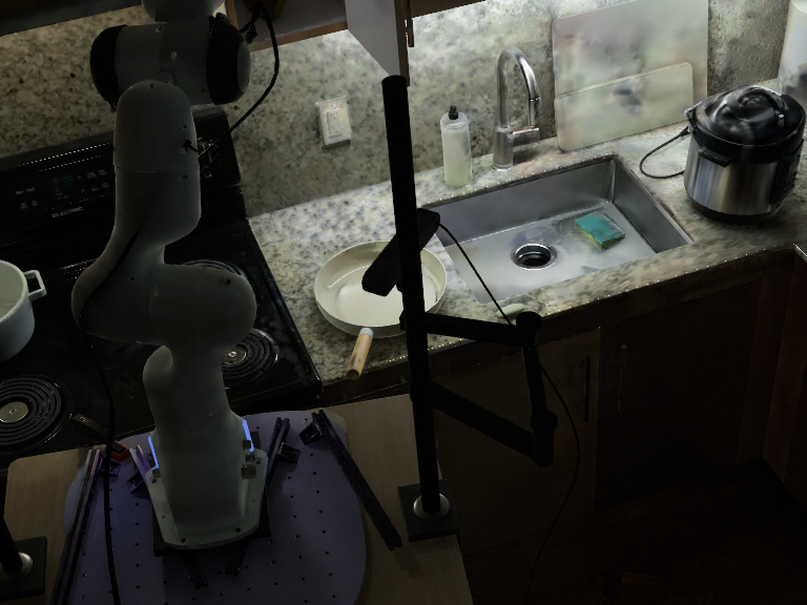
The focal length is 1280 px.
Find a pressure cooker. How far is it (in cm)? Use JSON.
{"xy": [725, 178], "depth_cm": 281.8}
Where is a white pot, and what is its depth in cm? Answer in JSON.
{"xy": [22, 326], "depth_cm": 259.6}
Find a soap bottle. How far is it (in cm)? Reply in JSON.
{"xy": [453, 147], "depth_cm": 299.6}
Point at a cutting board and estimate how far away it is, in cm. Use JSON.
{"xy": [580, 108], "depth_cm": 311.2}
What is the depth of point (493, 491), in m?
3.048
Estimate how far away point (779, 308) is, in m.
2.998
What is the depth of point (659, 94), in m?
3.164
